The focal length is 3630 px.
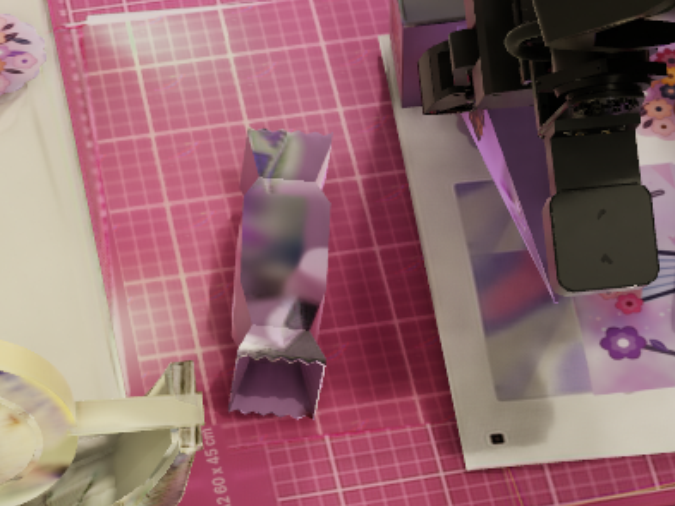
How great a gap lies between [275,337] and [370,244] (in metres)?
0.115

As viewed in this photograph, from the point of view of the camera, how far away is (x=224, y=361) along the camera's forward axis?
179.1 cm

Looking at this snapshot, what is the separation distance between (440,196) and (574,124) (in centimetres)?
26.5

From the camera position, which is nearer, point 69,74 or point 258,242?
point 258,242

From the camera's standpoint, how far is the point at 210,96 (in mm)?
1911

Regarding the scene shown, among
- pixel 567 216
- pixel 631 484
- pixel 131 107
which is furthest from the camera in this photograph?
pixel 131 107

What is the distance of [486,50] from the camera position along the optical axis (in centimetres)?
167.0

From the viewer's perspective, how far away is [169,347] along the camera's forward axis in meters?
1.797

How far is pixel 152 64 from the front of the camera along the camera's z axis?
1.927 meters

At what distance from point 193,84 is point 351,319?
183 millimetres

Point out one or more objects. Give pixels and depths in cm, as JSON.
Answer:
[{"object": "candy-shaped box", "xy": [289, 309], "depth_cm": 175.9}]

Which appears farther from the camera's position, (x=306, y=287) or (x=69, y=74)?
(x=69, y=74)

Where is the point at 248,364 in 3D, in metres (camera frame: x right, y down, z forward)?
(-0.044, 0.054, 1.772)

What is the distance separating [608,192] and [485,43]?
0.341 feet

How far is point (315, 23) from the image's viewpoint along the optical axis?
1.948 meters

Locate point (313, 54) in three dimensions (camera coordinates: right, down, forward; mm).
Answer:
(-13, -106, 1932)

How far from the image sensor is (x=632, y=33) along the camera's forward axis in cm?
153.8

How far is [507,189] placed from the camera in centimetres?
180.5
